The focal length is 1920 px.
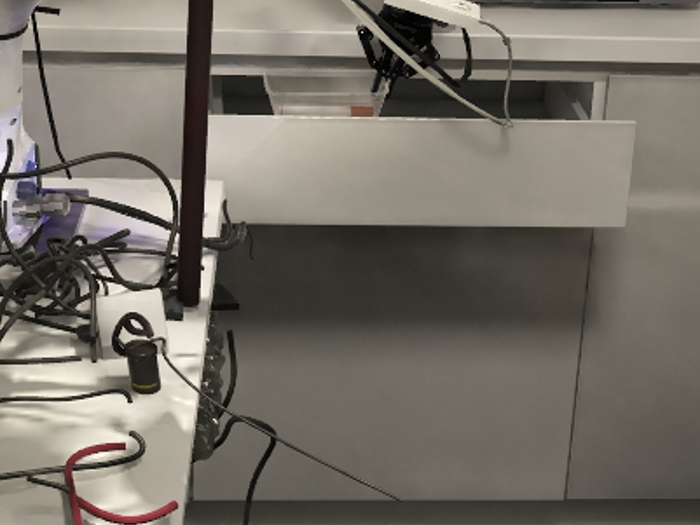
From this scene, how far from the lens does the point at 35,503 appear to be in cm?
179.1

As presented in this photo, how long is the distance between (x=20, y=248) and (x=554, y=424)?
1.072m

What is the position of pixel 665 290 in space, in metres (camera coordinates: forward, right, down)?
(2.972, 0.488, 0.043)

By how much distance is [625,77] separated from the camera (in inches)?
111.32

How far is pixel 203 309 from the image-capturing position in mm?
2200

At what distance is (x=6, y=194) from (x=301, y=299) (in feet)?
2.362

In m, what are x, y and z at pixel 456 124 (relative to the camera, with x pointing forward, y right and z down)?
(2.618, 0.145, -0.188)

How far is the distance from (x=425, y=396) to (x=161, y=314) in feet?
3.198

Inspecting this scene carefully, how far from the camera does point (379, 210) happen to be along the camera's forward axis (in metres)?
2.657

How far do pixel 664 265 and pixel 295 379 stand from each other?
0.594 meters

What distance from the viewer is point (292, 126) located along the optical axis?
2.599 m

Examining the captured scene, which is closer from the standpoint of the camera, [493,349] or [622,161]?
[622,161]

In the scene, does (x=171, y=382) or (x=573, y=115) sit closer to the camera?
(x=171, y=382)

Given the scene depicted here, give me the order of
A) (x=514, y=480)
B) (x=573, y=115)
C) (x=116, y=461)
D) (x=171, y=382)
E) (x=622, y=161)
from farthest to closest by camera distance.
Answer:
(x=514, y=480) → (x=573, y=115) → (x=622, y=161) → (x=171, y=382) → (x=116, y=461)

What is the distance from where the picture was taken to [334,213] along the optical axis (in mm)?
2653

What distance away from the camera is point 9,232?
2.321 meters

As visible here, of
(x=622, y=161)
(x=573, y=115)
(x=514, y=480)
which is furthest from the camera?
(x=514, y=480)

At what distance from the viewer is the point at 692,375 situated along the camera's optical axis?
303.7 centimetres

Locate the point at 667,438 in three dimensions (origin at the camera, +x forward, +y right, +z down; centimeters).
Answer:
(307.8, 50.8, 28.2)

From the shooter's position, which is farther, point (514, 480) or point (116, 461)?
point (514, 480)

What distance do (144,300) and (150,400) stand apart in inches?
6.27

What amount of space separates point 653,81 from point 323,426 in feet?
2.426

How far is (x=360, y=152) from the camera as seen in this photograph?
8.601 feet
